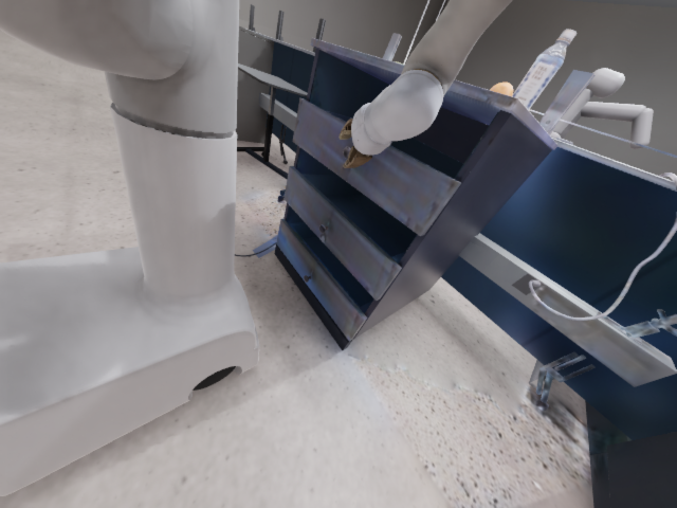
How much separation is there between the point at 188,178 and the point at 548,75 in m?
0.876

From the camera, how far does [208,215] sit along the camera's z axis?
14.98 inches

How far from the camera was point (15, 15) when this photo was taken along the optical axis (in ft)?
0.440

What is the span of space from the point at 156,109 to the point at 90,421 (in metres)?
0.545

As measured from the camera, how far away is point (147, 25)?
17.0 centimetres

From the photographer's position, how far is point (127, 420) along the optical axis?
0.451 meters

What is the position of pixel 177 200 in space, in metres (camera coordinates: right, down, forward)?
(-0.252, -0.083, 0.338)

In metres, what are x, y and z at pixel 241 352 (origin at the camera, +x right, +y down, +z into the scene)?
(-0.255, 0.261, 0.571)

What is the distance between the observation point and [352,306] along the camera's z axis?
2.421 feet

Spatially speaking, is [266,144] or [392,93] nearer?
[392,93]

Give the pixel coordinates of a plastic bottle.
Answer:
[528,91]

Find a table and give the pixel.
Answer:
(270, 126)

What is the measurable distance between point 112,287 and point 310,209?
1.859 feet

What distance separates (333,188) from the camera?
3.331ft

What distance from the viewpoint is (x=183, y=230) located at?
1.219ft

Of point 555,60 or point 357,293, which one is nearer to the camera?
point 555,60

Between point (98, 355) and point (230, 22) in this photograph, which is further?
point (98, 355)

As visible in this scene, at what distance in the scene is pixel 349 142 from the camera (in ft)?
1.977

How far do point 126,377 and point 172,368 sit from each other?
2.87 inches
